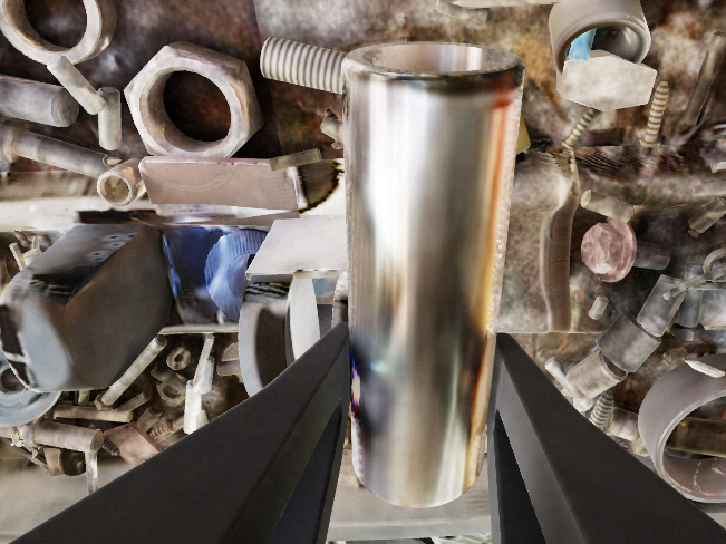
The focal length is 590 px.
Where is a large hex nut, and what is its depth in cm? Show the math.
Pixel: (219, 73)
Edges: (134, 122), (251, 83)
Apparent size = sqrt((251 - 134)**2 + (122 - 83)**2) = 123 px
True size ~ 3.7 cm
Depth = focal length * true size / apparent size = 590 * 3.7 / 123 = 17.7 cm
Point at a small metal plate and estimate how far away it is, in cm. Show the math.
Pixel: (230, 174)
Edges: (146, 189), (298, 193)
Apparent size = sqrt((298 - 146)**2 + (193 - 189)**2) = 152 px
True size ~ 4.9 cm
Depth = focal length * true size / apparent size = 590 * 4.9 / 152 = 19.0 cm
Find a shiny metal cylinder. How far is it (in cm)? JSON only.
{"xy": [434, 153], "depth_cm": 8.2}
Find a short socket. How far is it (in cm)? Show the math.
Pixel: (613, 9)
Edges: (549, 34), (645, 20)
Apparent size = sqrt((645 - 549)**2 + (34 - 20)**2) = 97 px
True size ~ 2.7 cm
Depth = focal length * true size / apparent size = 590 * 2.7 / 97 = 16.4 cm
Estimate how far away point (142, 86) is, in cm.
17.9
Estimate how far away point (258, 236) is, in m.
0.197
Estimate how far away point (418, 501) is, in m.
0.112
